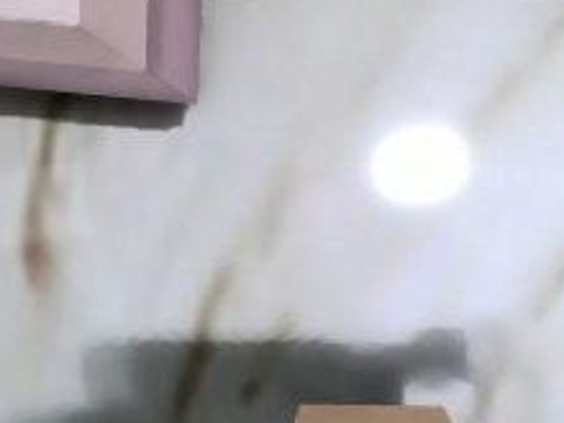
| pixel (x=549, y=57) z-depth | 0.140 meters |
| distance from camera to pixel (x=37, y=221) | 0.171 meters |
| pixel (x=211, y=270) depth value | 0.161 meters |
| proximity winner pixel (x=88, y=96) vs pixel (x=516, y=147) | Pixel (x=516, y=147) |
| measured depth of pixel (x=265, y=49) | 0.157 meters |
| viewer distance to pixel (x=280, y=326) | 0.156 meters |
